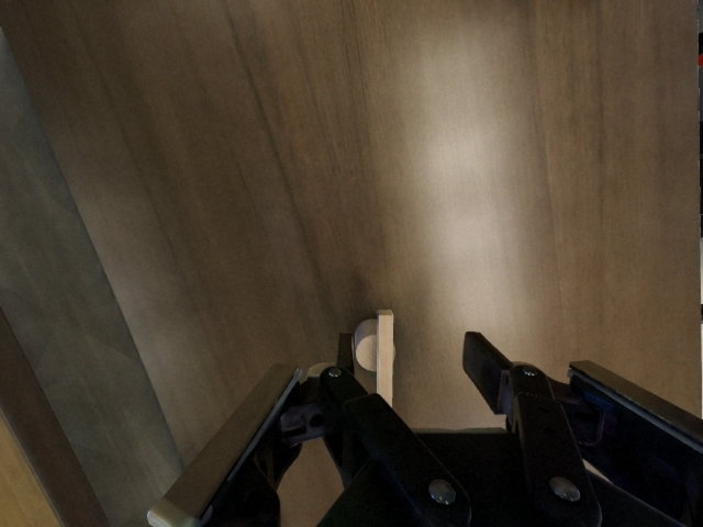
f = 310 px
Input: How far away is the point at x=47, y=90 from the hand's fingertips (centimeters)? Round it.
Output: The gap from the gripper tips to the point at x=47, y=90 is around 29 cm.
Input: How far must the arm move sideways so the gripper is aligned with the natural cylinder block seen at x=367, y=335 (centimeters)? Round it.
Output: Lining my fingers up with the natural cylinder block seen at x=367, y=335 takes a sideways move of 2 cm to the left.
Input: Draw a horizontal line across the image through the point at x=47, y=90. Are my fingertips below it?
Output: Yes.
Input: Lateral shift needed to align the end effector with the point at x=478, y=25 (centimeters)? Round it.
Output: Laterally, the point at x=478, y=25 lies away from the gripper tips by 6 cm to the right.
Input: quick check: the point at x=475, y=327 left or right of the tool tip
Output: For alignment with the point at x=475, y=327, the direction of travel is right.
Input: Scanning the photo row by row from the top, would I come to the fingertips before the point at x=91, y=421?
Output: Yes.
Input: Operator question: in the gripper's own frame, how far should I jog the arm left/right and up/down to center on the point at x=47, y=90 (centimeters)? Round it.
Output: The sideways and vertical offset from the gripper's axis to the point at x=47, y=90 is 24 cm to the left and 15 cm up.
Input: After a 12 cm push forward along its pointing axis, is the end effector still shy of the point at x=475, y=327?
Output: no
